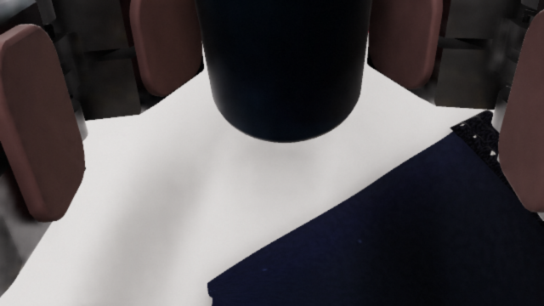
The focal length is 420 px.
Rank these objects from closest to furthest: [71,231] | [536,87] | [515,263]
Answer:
[536,87] → [515,263] → [71,231]

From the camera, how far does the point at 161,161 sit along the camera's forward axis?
22.7 cm

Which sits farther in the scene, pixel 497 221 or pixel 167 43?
pixel 497 221

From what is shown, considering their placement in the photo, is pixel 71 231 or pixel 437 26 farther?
pixel 71 231

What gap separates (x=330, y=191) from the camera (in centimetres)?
21.4

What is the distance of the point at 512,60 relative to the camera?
0.093 meters

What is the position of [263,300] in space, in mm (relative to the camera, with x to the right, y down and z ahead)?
(-4, 62, 179)

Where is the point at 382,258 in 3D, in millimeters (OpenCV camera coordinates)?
(49, 47, 187)

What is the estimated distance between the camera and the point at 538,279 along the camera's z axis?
179 millimetres

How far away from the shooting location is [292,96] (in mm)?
128

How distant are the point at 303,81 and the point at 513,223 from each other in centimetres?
13.4

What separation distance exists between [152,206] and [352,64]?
131mm

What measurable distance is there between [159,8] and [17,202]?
65 millimetres

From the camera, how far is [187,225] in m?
0.207

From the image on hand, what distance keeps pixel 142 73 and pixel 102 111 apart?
14 millimetres

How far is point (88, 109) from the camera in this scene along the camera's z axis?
108 millimetres

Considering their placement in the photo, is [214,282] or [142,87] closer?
[142,87]

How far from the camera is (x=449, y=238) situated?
0.190m

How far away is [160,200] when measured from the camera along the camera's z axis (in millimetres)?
215

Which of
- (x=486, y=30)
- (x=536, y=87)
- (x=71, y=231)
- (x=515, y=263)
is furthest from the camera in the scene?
(x=71, y=231)

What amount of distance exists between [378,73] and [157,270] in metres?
0.167

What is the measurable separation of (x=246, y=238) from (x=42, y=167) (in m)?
0.144

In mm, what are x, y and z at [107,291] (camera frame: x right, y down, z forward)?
(-74, 63, 191)
